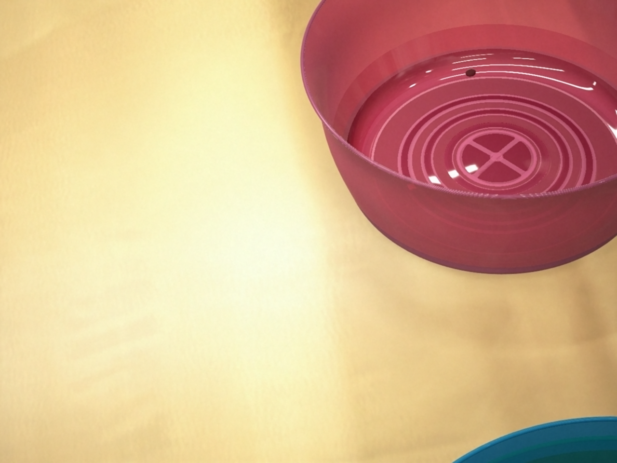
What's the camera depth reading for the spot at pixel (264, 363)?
45.3 cm
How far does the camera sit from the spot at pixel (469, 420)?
43.6 cm
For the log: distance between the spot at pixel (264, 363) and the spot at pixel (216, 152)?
8.9 cm
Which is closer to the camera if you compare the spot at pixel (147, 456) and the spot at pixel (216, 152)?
the spot at pixel (147, 456)
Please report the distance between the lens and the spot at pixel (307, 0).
56.1 cm
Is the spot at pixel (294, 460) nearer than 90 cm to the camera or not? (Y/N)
Y
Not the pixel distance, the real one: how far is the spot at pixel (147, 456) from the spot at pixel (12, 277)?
8.1 cm
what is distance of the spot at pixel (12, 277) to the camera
48.0 cm
